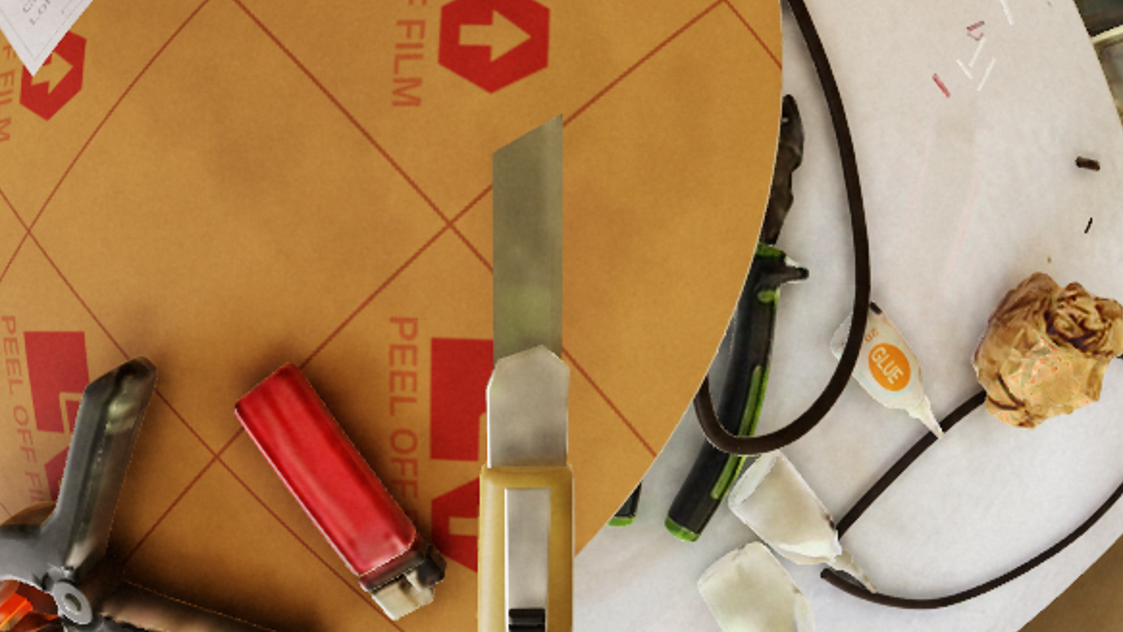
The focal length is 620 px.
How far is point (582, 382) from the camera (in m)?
0.164
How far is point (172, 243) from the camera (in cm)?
15.3
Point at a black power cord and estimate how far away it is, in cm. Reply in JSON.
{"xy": [852, 351], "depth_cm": 21.3}
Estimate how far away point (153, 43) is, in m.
0.137
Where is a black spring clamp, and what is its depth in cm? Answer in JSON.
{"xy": [85, 588], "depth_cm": 15.7}
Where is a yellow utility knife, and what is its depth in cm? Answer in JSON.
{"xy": [522, 207], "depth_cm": 7.8}
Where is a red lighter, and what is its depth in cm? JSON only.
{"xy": [384, 571], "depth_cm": 16.7}
